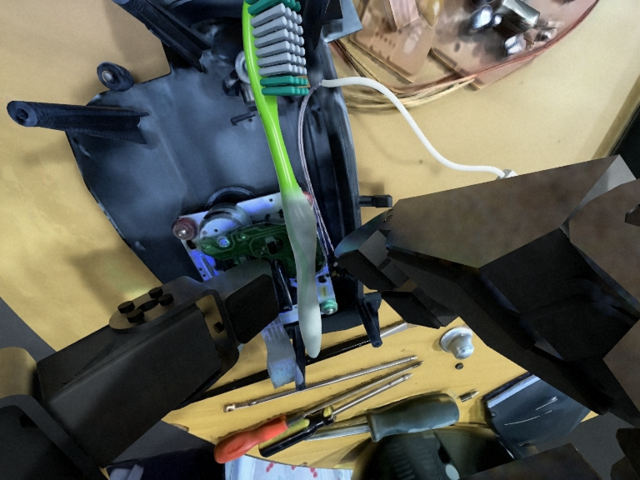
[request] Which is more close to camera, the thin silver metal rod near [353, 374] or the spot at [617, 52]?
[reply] spot at [617, 52]
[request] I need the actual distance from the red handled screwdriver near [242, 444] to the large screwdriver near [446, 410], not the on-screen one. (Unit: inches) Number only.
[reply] 8.9
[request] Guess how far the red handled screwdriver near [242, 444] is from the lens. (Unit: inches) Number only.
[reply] 9.4
